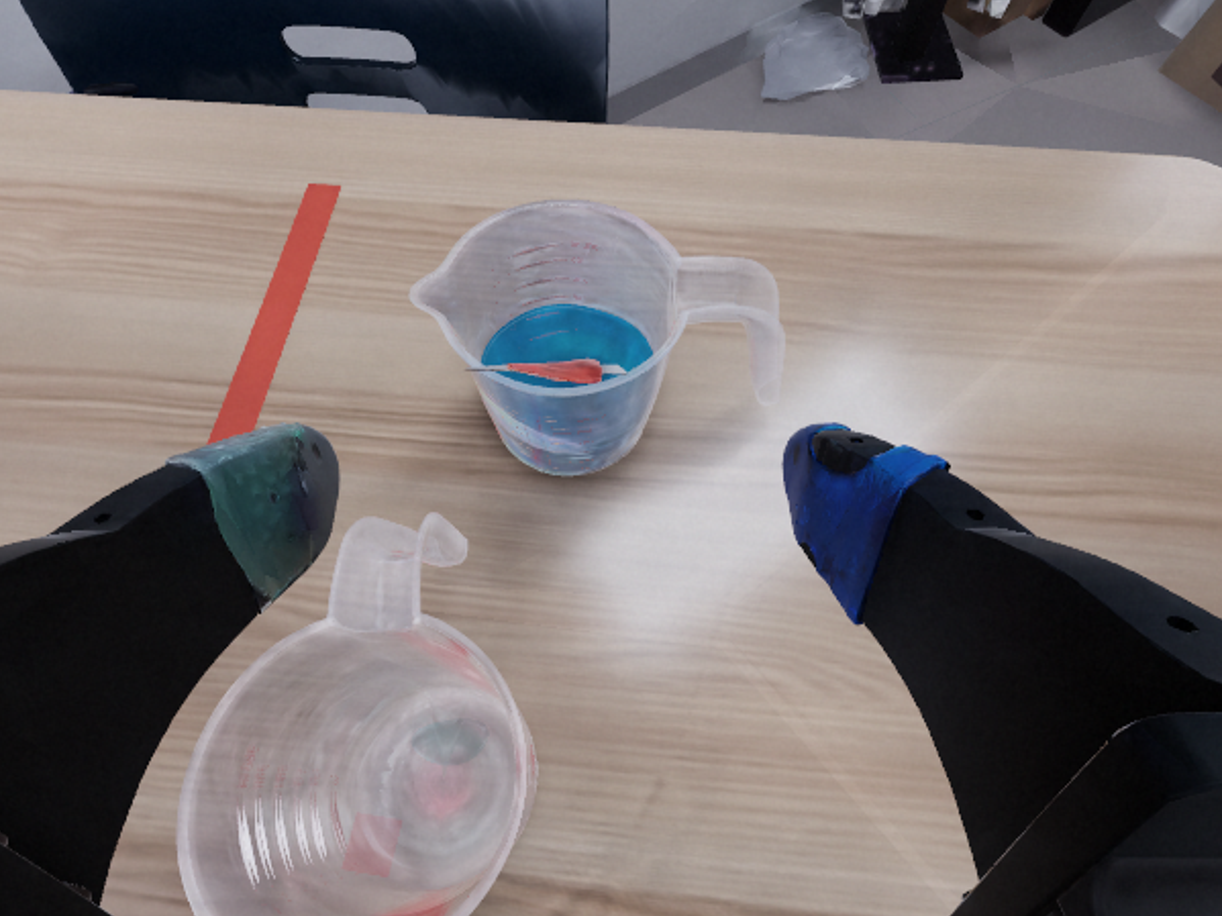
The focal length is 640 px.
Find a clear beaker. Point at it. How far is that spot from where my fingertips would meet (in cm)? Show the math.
Where the fingertips would meet: pixel (561, 427), depth ≈ 12.5 cm
Clear beaker: pixel (574, 272), depth ≈ 28.5 cm
Forward = object depth − fingertip depth = 28.5 − 12.5 = 16.0 cm
Right of the fingertips ≈ -0.7 cm
Down from the fingertips ≈ -8.3 cm
Straight-line distance = √(forward² + right² + down²) = √(16.0² + (-0.7)² + (-8.3)²) = 18.0 cm
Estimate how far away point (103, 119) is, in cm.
40.0
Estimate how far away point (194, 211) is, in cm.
37.0
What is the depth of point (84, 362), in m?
0.330
